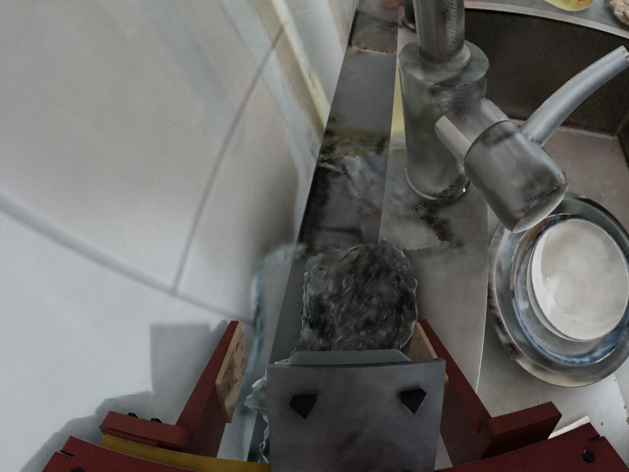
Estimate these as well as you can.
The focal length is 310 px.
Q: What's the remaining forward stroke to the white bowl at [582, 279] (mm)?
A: 131 millimeters.
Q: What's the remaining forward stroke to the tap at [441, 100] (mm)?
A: 17 millimeters.
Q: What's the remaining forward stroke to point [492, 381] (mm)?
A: 115 millimeters.
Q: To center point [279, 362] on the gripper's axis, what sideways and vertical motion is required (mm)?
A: 24 millimeters to the left, then 20 millimeters down.
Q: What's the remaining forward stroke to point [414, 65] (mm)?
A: 23 millimeters.
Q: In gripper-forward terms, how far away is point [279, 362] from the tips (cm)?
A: 1.1 centimeters.
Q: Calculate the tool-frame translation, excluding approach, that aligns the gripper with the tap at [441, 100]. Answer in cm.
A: 4.8 centimeters to the right, then 10.7 centimeters up.
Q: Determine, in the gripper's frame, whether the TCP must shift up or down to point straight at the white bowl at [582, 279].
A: Down.
